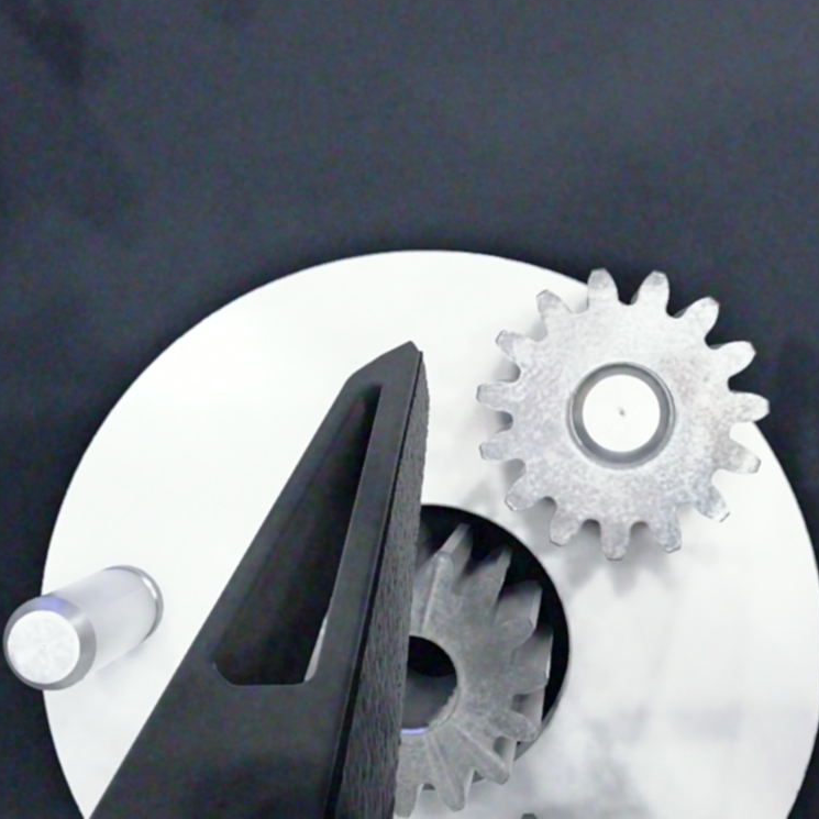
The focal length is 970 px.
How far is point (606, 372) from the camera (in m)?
0.140
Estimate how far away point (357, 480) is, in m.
0.108
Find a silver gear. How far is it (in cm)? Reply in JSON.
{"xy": [543, 439], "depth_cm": 13.9}
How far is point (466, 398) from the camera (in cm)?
16.5
